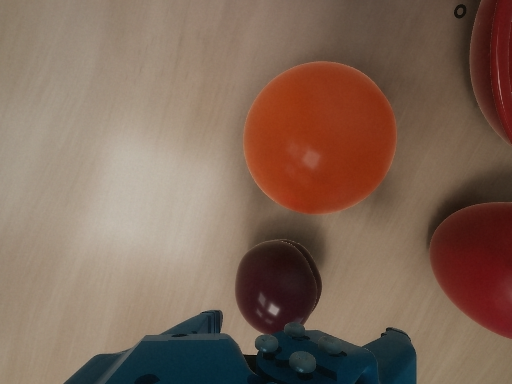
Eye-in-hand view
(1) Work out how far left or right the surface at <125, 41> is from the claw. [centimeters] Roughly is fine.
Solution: 7 cm to the left
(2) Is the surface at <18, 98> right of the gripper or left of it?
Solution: left
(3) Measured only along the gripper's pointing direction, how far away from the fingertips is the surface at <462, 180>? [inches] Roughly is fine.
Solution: approximately 2 in
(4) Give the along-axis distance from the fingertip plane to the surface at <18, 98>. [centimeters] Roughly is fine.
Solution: approximately 2 cm
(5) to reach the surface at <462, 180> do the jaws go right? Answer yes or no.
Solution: yes
